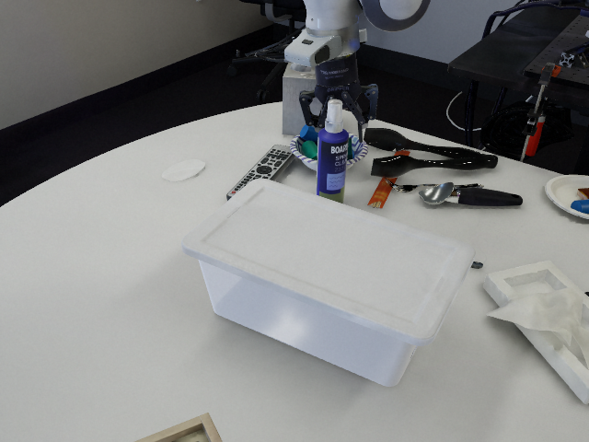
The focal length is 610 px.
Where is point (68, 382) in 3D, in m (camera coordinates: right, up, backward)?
(-0.277, -0.198, -0.750)

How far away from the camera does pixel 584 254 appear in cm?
98.0

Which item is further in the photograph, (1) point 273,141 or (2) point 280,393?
(1) point 273,141

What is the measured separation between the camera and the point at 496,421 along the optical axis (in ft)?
2.35

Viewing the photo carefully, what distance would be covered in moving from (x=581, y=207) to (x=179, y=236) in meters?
0.69

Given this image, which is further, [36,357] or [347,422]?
[36,357]

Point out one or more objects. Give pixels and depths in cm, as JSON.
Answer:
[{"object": "spray bottle", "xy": [334, 162], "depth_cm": 101.1}, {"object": "paper napkin", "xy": [555, 310], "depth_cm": 83.0}]

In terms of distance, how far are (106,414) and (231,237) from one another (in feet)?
0.85

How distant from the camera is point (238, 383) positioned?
2.474ft

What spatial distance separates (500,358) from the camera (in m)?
0.80

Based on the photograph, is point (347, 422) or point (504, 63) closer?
point (347, 422)

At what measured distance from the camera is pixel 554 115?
4.234ft

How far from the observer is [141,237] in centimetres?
99.3

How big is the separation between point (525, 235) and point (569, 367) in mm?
313

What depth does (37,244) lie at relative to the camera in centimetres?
97.1

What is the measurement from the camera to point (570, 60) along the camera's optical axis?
1.21 meters

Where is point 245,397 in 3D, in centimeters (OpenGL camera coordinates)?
(-5.9, -21.3, -73.7)

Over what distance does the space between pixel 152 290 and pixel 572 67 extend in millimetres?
918
